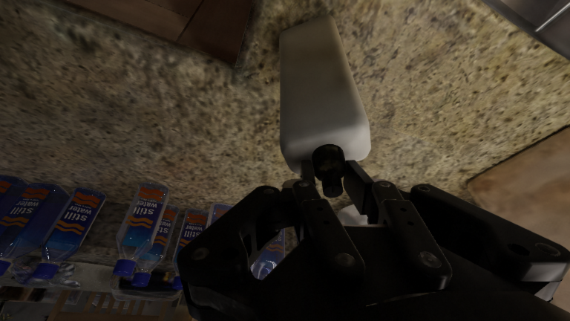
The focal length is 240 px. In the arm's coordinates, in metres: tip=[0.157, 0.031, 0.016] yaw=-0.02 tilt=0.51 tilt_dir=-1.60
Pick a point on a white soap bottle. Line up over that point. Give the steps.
White soap bottle: at (323, 110)
Where the gripper would land: (326, 168)
Gap right in the picture ≈ -0.003 m
Gap up in the picture ≈ 0.030 m
Picture right, in the arm's axes = (cos(yaw), sin(yaw)) = (cos(-0.02), sin(-0.02)) = (1.000, -0.020)
Picture up, in the arm's axes = (-sin(yaw), cos(yaw)) = (0.020, 1.000)
Move = gap right * picture right + gap up * picture up = -0.003 * (1.000, -0.020) + 0.030 * (0.020, 1.000) = (-0.002, 0.030) m
Target = tip + move = (0.157, 0.031) + (-0.002, 0.030) = (0.155, 0.061) m
Distance to move = sqrt((-0.002)^2 + 0.030^2) = 0.030 m
Lined up before the move (within 0.02 m)? 0.030 >= 0.02, so no
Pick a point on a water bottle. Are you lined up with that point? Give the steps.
Water bottle: at (140, 217)
Where the gripper would land: (326, 168)
Gap right in the picture ≈ -0.314 m
Gap up in the picture ≈ -0.287 m
Picture right, in the arm's axes = (cos(yaw), sin(yaw)) = (cos(-0.02), sin(-0.02)) = (1.000, -0.020)
Picture up, in the arm's axes = (-sin(yaw), cos(yaw)) = (0.020, 1.000)
Move = gap right * picture right + gap up * picture up = -0.314 * (1.000, -0.020) + (-0.287) * (0.020, 1.000) = (-0.320, -0.281) m
Target = tip + move = (0.157, 0.031) + (-0.320, -0.281) = (-0.163, -0.250) m
Distance to move = sqrt((-0.320)^2 + (-0.281)^2) = 0.426 m
Lined up (within 0.02 m)? 0.426 >= 0.02, so no
